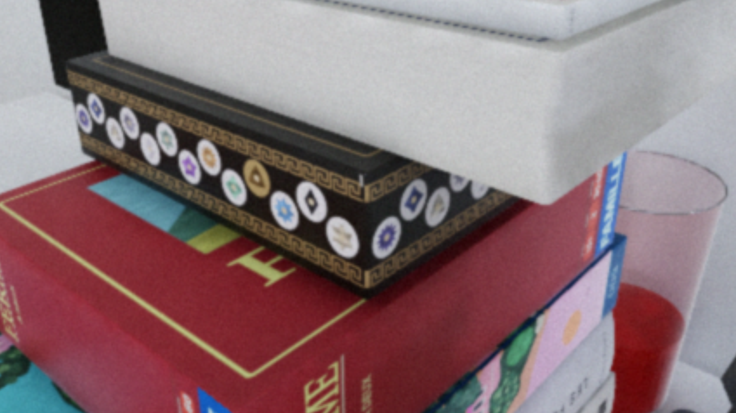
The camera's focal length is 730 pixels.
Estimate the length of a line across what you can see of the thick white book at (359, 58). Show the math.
True span ≈ 25.8 cm
Edge pixels: (105, 33), (709, 93)
Span in the image = √((709 - 105)² + (93 - 33)²) = 607 px
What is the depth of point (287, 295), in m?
0.259
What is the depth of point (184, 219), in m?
0.312
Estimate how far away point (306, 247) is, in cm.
26.7
